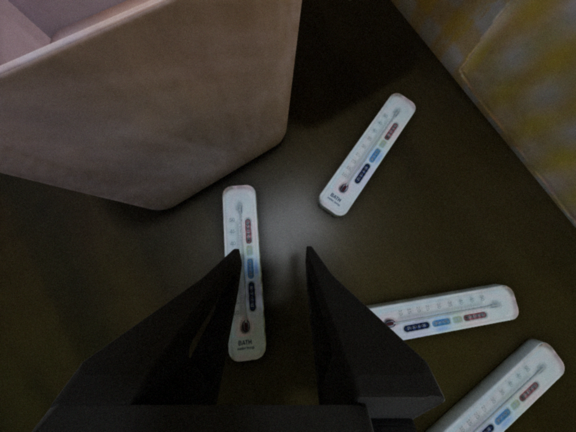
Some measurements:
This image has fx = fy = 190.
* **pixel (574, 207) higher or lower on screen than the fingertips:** Higher
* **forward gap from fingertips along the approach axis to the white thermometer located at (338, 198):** 68 mm
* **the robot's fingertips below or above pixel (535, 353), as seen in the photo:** Above
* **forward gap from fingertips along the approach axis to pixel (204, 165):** 51 mm
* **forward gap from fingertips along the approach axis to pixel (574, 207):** 77 mm
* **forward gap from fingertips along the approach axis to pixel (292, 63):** 55 mm
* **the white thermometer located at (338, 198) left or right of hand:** Right
